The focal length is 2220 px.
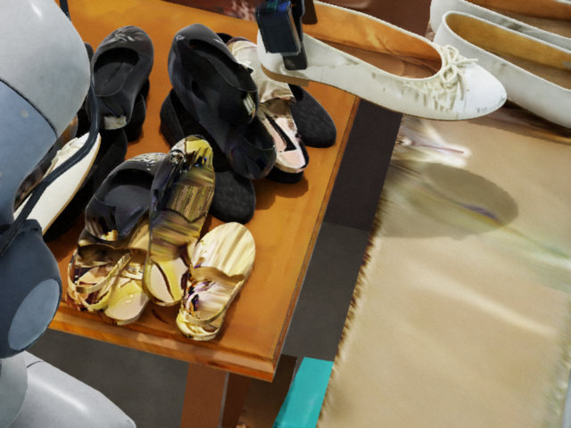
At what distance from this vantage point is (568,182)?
220.0 centimetres

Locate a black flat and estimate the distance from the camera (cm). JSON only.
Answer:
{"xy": [208, 59], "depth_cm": 296.5}

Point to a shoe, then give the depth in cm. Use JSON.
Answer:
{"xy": [179, 200], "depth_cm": 289.2}

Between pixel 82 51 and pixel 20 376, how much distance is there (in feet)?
1.14

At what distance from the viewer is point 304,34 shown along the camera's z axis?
2.10 meters

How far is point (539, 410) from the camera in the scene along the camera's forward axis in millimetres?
1962

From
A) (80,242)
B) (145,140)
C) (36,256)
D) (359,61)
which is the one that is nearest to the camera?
(36,256)

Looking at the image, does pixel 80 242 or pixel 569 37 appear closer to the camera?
pixel 569 37

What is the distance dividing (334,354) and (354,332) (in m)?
1.89

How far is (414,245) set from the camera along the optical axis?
210.5cm

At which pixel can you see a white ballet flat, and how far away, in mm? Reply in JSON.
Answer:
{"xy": [427, 80], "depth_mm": 2114}

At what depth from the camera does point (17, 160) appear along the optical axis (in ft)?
5.91

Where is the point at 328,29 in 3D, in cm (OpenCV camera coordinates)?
(4.2, -18.0, 216.5)

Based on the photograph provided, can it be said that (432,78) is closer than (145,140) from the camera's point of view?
Yes

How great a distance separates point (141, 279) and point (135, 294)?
0.03m

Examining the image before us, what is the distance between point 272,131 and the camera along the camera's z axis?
302.4 cm

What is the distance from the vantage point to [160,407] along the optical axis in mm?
3736

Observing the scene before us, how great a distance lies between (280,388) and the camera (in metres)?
2.94

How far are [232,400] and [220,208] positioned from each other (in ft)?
2.65

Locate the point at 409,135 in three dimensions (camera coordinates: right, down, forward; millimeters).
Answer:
(124, -79, 2225)
